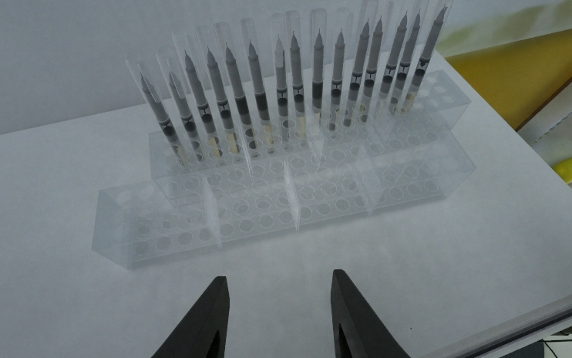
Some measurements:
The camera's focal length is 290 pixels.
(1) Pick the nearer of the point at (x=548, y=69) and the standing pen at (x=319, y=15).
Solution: The standing pen at (x=319, y=15).
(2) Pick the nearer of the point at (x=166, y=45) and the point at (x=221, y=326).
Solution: The point at (x=221, y=326).
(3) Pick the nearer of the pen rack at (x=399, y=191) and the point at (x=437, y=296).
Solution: The point at (x=437, y=296).
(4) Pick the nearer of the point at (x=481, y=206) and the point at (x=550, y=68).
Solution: The point at (x=481, y=206).
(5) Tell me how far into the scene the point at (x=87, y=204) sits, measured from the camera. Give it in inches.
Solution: 11.1 inches.
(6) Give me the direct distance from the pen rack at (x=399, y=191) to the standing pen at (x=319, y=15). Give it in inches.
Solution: 7.0 inches.
